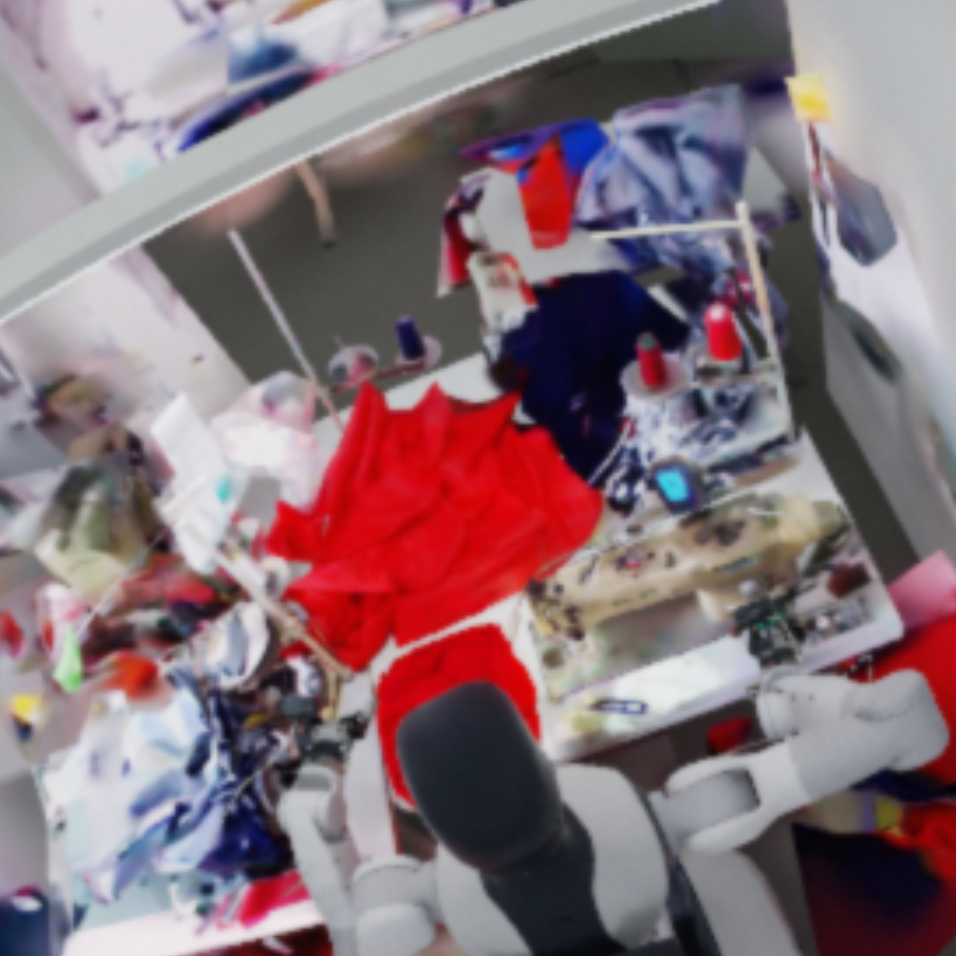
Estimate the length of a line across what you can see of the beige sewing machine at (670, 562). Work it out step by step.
Actual span: about 45.2 cm
Endpoints: (563, 644), (763, 493)
Span in pixels = sqrt((763 - 563)^2 + (644 - 493)^2) = 251 px
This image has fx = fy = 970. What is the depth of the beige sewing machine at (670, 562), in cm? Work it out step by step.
Depth = focal length * actual span / span in pixels = 970 * 45.2 / 251 = 174.7 cm
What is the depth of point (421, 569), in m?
1.944
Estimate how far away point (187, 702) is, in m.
1.696
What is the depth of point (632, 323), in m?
2.107
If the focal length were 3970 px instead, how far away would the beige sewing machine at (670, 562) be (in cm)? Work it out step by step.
Depth = focal length * actual span / span in pixels = 3970 * 45.2 / 251 = 714.9 cm
